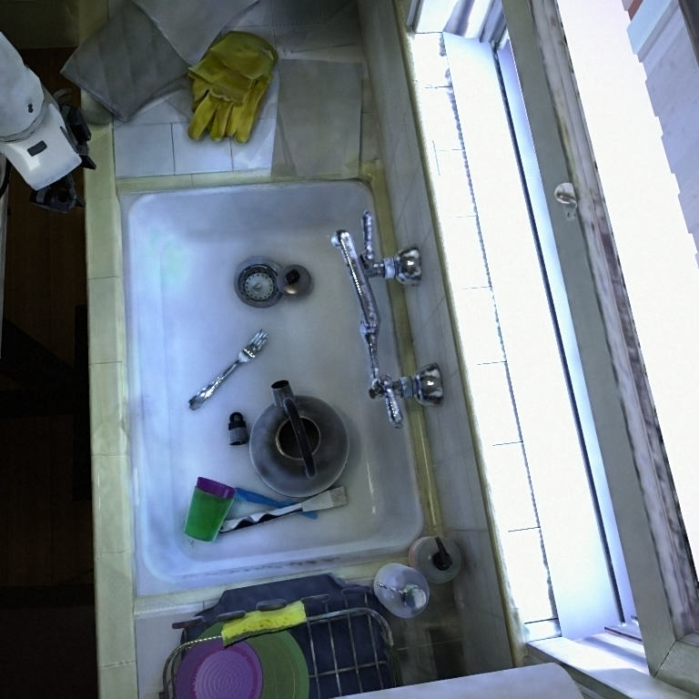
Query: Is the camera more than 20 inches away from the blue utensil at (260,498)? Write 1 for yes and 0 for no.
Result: 1
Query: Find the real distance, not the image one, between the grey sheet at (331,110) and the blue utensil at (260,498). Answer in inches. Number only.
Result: 30.4
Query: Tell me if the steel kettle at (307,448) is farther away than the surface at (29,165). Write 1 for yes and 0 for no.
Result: 1
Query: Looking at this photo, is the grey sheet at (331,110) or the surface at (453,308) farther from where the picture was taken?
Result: grey sheet at (331,110)
